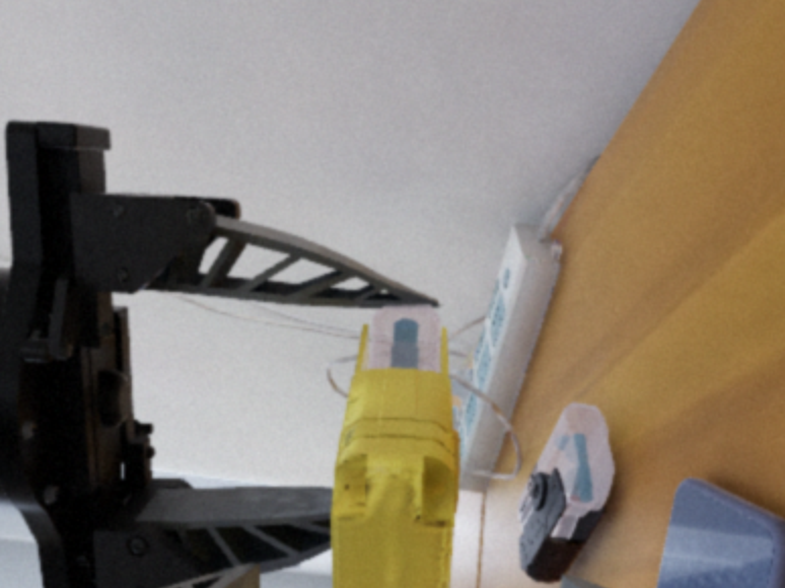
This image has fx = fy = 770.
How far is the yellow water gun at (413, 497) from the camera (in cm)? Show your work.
Physical size ≈ 2.3 cm
Edges: (332, 490), (458, 501)
Apparent size = √((458 − 332)² + (501 − 490)²) = 126 px
Depth = focal length × physical size / apparent size = 770 × 2.3 / 126 = 14.1 cm
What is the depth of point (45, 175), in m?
0.189
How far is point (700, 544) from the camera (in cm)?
27.5
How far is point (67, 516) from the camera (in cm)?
20.9
